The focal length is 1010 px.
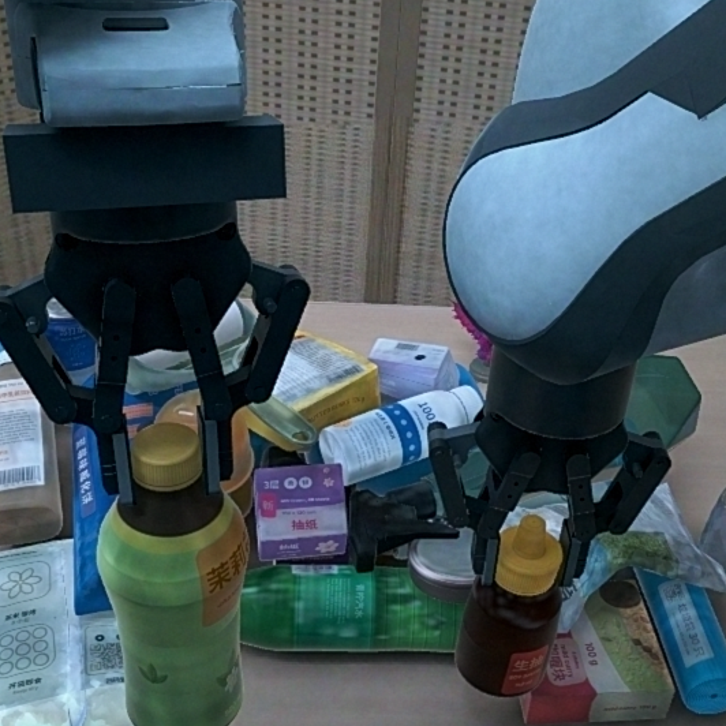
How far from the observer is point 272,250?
6.410 ft

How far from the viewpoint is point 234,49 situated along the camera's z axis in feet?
1.08

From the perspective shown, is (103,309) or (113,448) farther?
(113,448)

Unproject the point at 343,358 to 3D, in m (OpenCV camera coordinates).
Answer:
(-0.016, -0.004, 0.834)

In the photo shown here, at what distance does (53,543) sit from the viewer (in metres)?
0.78

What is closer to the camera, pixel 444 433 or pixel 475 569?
pixel 444 433

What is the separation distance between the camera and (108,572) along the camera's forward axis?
1.533 feet

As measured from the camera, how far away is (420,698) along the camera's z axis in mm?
697

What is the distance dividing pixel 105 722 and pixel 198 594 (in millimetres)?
243

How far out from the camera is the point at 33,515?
0.75 metres

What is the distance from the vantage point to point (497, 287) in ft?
1.12

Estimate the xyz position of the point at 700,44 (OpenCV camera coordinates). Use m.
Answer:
(0.092, -0.087, 0.275)

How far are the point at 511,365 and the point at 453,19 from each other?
4.202 ft

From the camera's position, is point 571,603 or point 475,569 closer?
point 475,569

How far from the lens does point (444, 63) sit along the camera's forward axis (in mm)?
1698

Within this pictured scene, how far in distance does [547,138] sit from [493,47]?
1.43 m

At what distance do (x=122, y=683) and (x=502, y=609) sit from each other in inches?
10.08
